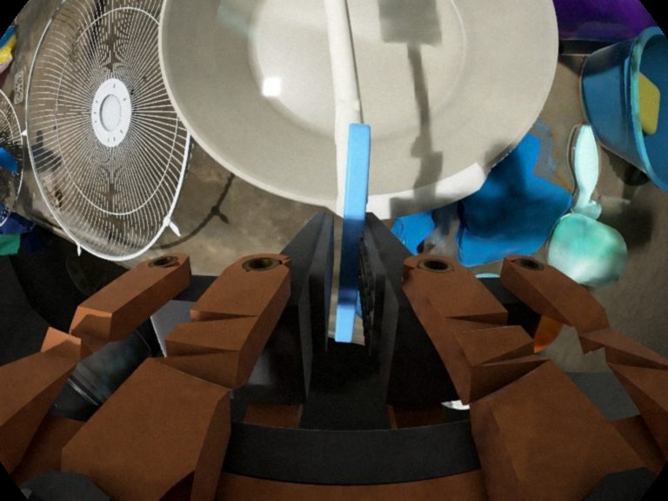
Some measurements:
From the camera, how far is the spot at pixel (x=637, y=297) in centimetres? Reply in plain English.
=> I'd estimate 30.5 cm.
camera distance: the spot at pixel (x=591, y=174) less than the spot at pixel (x=160, y=360)?
=> No
Is it the spot at pixel (x=89, y=400) or the light teal dipper at (x=577, y=230) that's closer to the camera? Reply in plain English.
=> Going with the light teal dipper at (x=577, y=230).
depth of the spot at pixel (x=484, y=255)
Give it in centimetres. Reply in plain English.
=> Around 27.0 cm.
Not the pixel distance, the real one: how far is the spot at pixel (x=591, y=174) from the light teal dipper at (x=577, y=230) in centimetres? Reply in plain English.
=> Just about 7.6 cm.
